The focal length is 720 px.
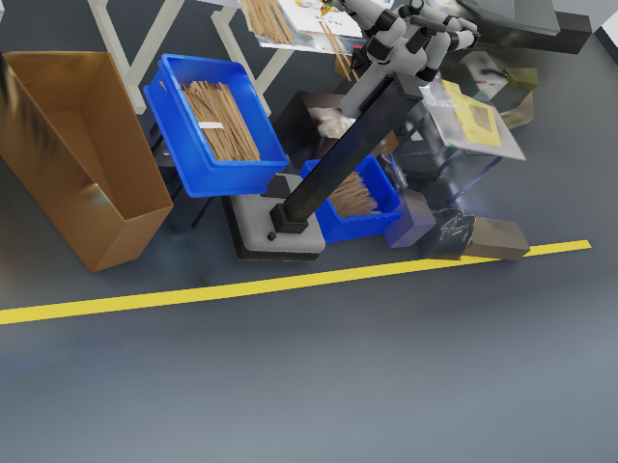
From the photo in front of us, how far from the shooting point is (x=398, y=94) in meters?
2.963

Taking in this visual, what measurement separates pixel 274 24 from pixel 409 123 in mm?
2059

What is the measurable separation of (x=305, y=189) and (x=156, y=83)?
83.8 centimetres

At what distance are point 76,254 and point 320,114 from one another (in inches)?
68.84

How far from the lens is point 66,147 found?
9.409ft

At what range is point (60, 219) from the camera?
310.7 cm

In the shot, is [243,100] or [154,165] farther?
[243,100]

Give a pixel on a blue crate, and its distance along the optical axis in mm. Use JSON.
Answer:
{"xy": [191, 145], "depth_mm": 2984}

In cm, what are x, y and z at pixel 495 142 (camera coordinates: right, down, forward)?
(111.6, -53.3, 432.9)

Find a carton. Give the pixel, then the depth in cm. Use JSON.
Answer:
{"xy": [514, 243], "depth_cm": 481.7}

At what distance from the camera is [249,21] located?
3.131 metres

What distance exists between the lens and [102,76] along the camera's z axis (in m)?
3.353

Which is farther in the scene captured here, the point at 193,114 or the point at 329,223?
the point at 329,223

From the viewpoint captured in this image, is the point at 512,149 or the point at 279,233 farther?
the point at 512,149

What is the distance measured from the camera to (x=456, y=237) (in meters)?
4.390

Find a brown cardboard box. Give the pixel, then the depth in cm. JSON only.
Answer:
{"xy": [90, 171], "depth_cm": 341.9}

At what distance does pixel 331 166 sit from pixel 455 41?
2.487ft

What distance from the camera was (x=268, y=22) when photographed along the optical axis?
10.463 ft

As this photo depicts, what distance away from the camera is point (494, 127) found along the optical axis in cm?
442.6

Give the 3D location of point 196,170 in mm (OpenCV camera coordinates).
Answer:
(-462, -252, 2974)
